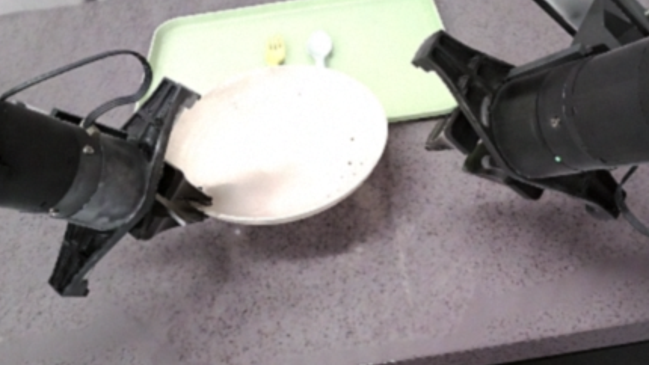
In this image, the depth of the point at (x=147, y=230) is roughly 38.5 cm.
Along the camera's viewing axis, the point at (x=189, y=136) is 51.5 cm out.
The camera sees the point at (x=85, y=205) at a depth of 33.8 cm.
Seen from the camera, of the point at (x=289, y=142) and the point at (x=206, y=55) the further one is the point at (x=206, y=55).
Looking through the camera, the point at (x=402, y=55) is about 66.0 cm away.
